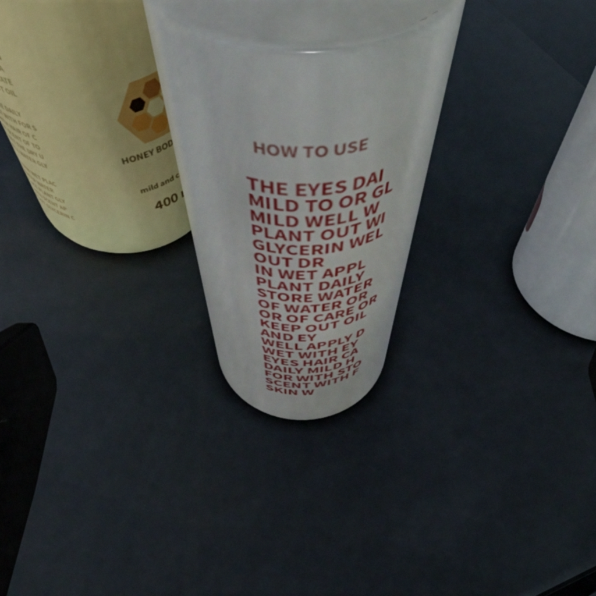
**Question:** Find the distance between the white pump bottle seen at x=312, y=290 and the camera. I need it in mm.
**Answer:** 139 mm

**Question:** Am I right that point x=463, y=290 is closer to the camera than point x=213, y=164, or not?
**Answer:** nope

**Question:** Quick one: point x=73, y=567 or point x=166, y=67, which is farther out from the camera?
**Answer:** point x=73, y=567

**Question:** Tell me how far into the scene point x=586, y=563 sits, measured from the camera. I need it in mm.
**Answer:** 171 mm

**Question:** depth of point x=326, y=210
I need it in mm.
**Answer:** 118 mm

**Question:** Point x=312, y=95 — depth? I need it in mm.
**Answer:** 97 mm

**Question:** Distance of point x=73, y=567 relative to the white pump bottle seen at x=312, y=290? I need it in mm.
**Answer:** 107 mm

